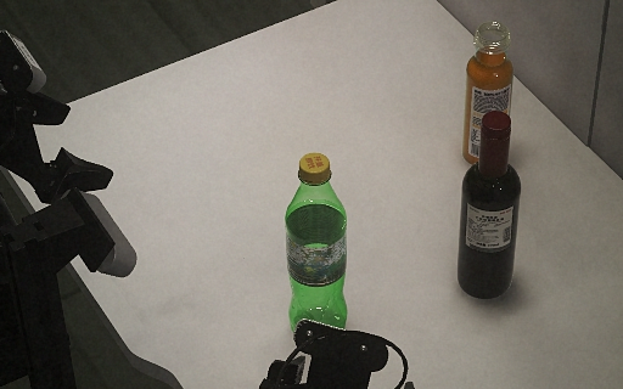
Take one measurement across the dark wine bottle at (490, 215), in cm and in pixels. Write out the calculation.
Real size ≈ 6.0 cm
Endpoints: (460, 213), (518, 217)
Apparent size = √((518 - 460)² + (217 - 213)²) = 58 px
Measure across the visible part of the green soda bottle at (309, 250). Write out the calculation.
Real size ≈ 6.1 cm
Endpoints: (286, 251), (346, 250)
Apparent size = √((346 - 286)² + (251 - 250)²) = 60 px
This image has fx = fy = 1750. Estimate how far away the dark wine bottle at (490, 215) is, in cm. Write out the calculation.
Distance from the camera = focal length · real size / apparent size = 1750 · 6.0 / 58 = 181.0 cm
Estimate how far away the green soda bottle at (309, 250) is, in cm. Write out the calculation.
Distance from the camera = focal length · real size / apparent size = 1750 · 6.1 / 60 = 177.9 cm
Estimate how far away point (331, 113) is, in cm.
210.8
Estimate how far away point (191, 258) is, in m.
1.942
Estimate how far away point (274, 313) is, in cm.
188.2
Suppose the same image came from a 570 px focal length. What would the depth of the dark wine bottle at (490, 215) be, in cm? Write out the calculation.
Distance from the camera = focal length · real size / apparent size = 570 · 6.0 / 58 = 59.0 cm
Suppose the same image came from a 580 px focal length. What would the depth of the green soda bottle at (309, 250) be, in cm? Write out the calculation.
Distance from the camera = focal length · real size / apparent size = 580 · 6.1 / 60 = 59.0 cm
